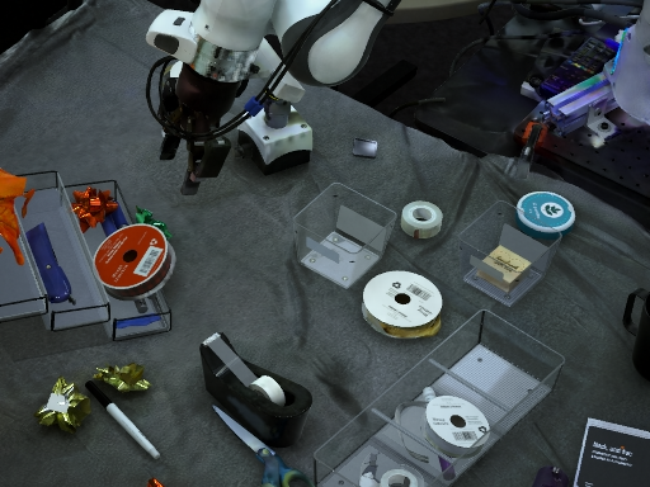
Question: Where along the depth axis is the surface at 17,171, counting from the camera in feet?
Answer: Approximately 9.5 ft.

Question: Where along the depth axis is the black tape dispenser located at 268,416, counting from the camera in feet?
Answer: Approximately 8.3 ft.

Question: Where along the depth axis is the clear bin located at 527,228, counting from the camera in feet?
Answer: Approximately 9.2 ft.

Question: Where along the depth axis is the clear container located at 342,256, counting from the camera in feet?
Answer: Approximately 9.0 ft.

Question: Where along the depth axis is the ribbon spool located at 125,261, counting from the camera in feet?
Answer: Approximately 8.9 ft.

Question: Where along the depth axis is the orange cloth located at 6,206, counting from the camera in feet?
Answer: Approximately 8.7 ft.

